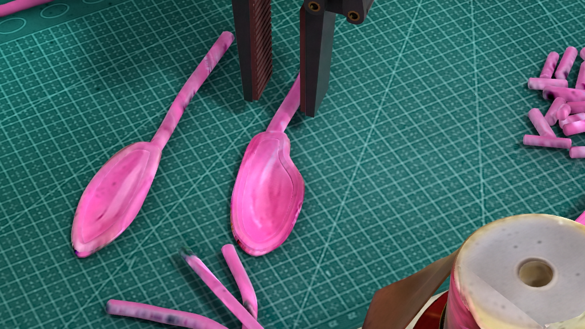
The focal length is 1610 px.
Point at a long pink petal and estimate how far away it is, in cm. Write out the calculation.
Location: (265, 180)
Edges: (244, 154), (298, 170)
Span in the image = sqrt((298 - 244)^2 + (170 - 154)^2) = 56 px
True span: about 2.9 cm
Depth = focal length * true span / span in the image = 1610 * 2.9 / 56 = 83.4 cm
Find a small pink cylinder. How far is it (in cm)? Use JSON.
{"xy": [537, 116], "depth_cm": 82.7}
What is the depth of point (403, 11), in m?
0.896
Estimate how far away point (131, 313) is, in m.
0.743
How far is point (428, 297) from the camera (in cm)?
54.5
